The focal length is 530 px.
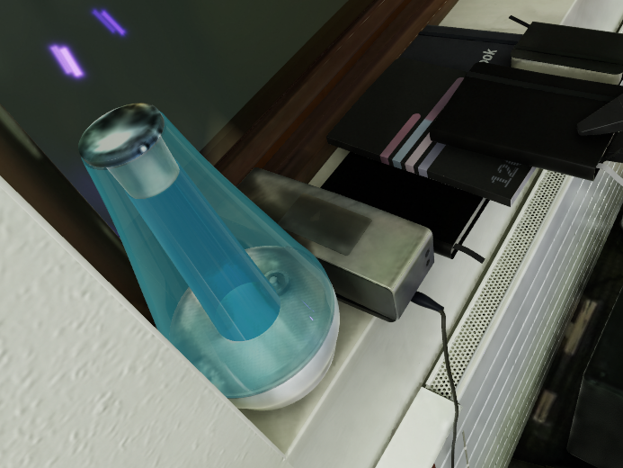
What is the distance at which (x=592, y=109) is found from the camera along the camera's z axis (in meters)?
0.42

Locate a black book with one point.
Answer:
[546, 112]

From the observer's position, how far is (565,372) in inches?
54.37

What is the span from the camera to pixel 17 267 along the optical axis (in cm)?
17.5

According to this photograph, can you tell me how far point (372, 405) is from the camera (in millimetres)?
460

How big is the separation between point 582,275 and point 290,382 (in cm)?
105.4

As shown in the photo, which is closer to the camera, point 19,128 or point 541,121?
point 19,128

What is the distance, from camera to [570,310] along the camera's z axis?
3.932ft

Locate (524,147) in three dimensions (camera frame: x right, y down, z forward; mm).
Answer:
(173, -70, 417)

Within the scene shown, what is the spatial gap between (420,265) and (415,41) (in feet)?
1.10

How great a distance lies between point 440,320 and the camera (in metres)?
0.55

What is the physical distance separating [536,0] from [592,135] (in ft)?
1.00

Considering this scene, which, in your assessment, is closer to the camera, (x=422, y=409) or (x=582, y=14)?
(x=422, y=409)

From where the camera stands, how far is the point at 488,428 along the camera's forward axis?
2.412 feet

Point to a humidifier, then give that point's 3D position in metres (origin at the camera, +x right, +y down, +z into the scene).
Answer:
[197,273], at (-0.059, 0.021, 0.279)

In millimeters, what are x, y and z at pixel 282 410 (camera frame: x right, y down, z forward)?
(-20, 129, 381)

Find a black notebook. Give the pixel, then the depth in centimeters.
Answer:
[376, 128], 50.9 centimeters

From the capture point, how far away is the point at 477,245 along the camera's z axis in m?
0.58

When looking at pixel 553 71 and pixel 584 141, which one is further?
pixel 553 71

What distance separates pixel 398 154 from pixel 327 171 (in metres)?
0.08
